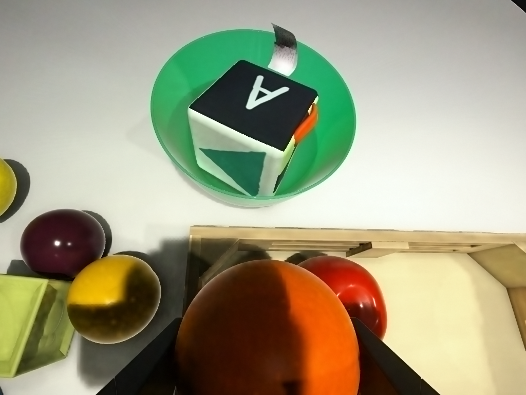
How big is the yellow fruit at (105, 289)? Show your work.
Physical size ≈ 5.7 cm
Endpoints: (87, 265), (139, 332)
Size in the image = √((139 - 87)² + (332 - 265)²) = 85 px
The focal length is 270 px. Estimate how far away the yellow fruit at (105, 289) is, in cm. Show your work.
Depth = focal length × physical size / size in the image = 270 × 5.7 / 85 = 18.1 cm
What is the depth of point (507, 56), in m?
0.388
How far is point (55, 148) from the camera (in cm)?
26.0
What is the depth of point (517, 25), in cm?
41.7
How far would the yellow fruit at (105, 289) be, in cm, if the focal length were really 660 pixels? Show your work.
Depth = focal length × physical size / size in the image = 660 × 5.7 / 85 = 44.3 cm
